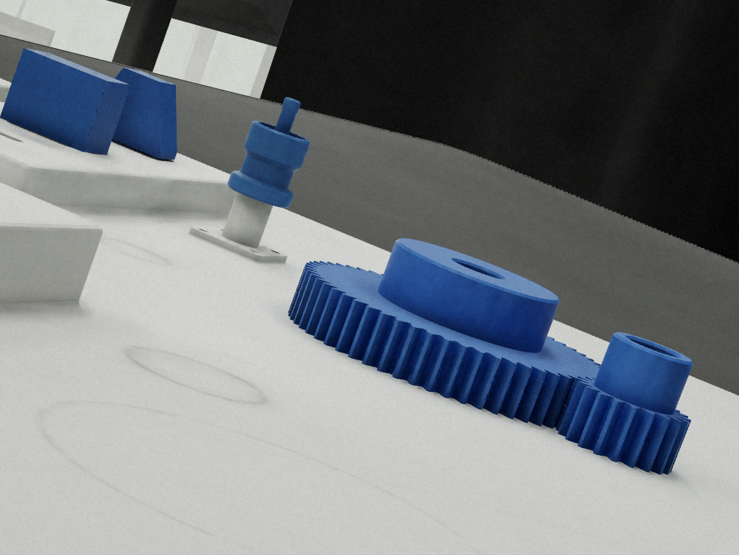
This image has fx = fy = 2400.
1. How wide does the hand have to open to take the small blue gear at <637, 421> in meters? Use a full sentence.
A grasp on the small blue gear at <637, 421> requires a jaw opening of about 0.022m.
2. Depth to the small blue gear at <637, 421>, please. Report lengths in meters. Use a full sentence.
The distance from the camera to the small blue gear at <637, 421> comes out to 0.429m.
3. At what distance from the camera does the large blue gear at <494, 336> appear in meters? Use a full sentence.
Along the camera's viewing axis, the large blue gear at <494, 336> is 0.443m out.
